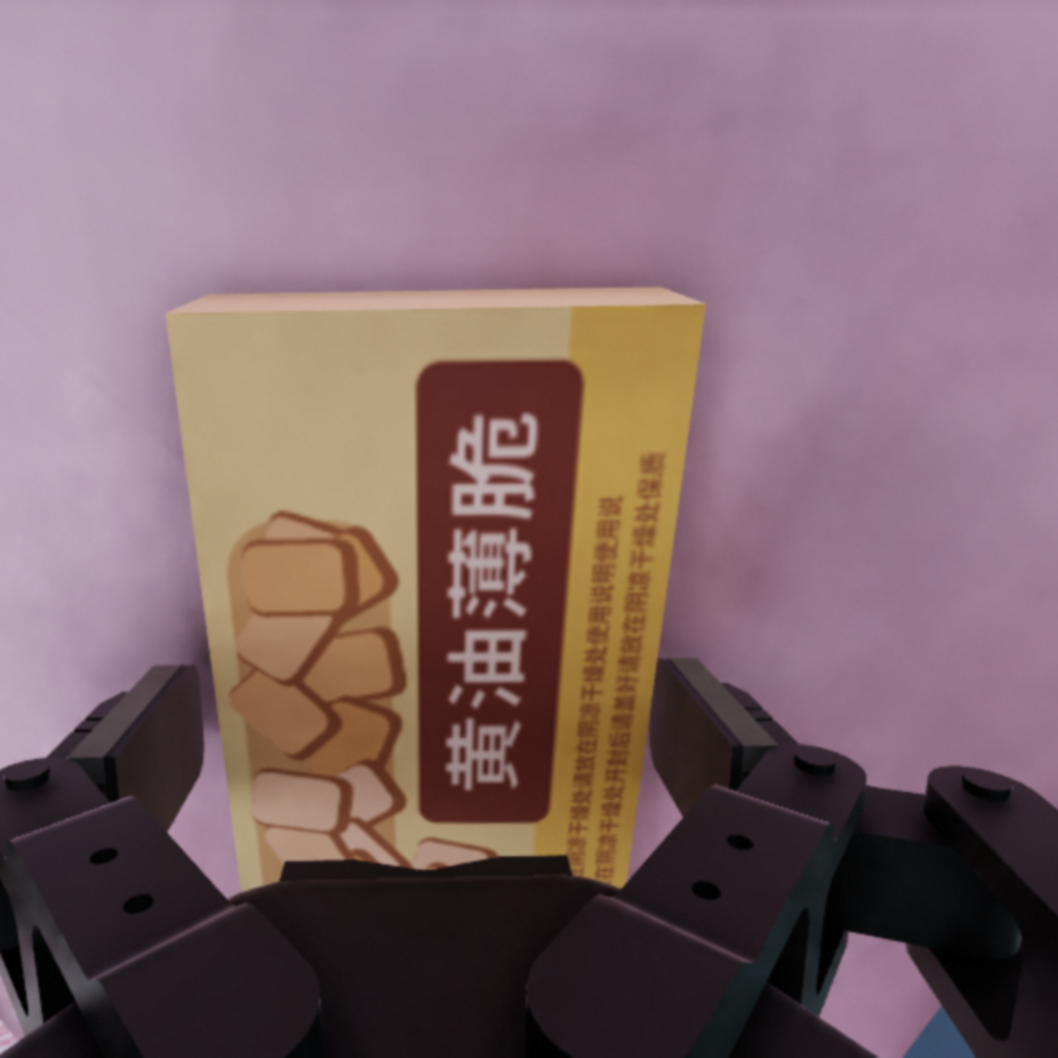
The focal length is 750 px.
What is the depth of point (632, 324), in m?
0.102
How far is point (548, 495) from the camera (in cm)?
11.1
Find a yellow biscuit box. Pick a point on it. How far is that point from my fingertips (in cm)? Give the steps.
Where the fingertips would meet: pixel (428, 695), depth ≈ 14.8 cm
Yellow biscuit box: pixel (432, 590), depth ≈ 11.7 cm
Ahead = object depth − fingertip depth = 11.7 − 14.8 = -3.1 cm
Right of the fingertips ≈ 0.2 cm
Down from the fingertips ≈ -2.3 cm
Distance = √(ahead² + right² + down²) = √((-3.1)² + 0.2² + (-2.3)²) = 3.9 cm
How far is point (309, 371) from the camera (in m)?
0.103
